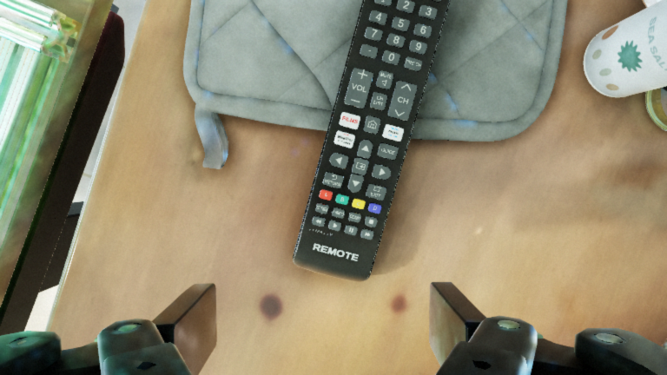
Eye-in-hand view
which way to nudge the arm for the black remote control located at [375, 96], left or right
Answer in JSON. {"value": "right"}
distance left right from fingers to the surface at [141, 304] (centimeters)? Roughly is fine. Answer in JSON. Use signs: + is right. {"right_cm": -11}
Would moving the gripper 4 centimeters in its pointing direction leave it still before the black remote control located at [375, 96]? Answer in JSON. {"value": true}
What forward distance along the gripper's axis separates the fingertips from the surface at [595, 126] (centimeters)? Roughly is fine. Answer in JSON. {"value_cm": 10}
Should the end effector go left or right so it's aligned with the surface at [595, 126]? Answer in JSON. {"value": "right"}
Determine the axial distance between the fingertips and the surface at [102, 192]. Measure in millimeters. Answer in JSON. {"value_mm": 102}
